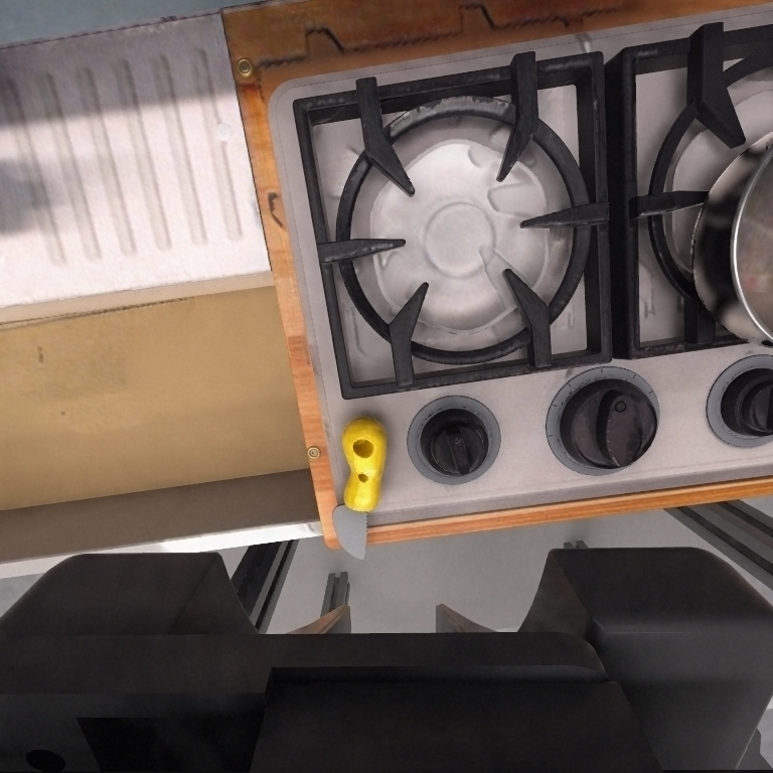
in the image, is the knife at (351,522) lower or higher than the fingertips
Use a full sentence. In the image, the knife at (351,522) appears higher than the fingertips.
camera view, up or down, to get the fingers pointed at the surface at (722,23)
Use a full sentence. Judging by the wrist camera, the tool tip reaches alignment with the surface at (722,23) by moving up.
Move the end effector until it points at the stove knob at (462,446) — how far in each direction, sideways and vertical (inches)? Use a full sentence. To point right at the stove knob at (462,446), I need to shift 1.4 inches to the right and 1.1 inches up.
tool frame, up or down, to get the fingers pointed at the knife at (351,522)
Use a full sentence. In the gripper's frame, the vertical direction toward the knife at (351,522) is down.
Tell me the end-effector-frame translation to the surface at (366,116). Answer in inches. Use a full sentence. Measured from the fingertips in the end effector's frame, the surface at (366,116) lies 0.5 inches to the left, 6.8 inches up and 3.8 inches forward.
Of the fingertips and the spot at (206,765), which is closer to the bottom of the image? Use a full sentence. The spot at (206,765) is nearer the bottom of the image than the fingertips.
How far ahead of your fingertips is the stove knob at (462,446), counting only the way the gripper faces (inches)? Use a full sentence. The approach depth from the fingertips to the stove knob at (462,446) is about 2.8 inches.
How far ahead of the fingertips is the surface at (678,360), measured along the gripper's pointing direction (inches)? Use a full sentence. The surface at (678,360) lies ahead of the gripper tips, along the gripper axis, by 4.0 inches.
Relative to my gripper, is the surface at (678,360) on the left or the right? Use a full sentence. To bring the tool in line with the surface at (678,360), nudge it right.
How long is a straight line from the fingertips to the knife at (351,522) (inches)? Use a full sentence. The distance separating the knife from the fingertips is 3.3 inches.
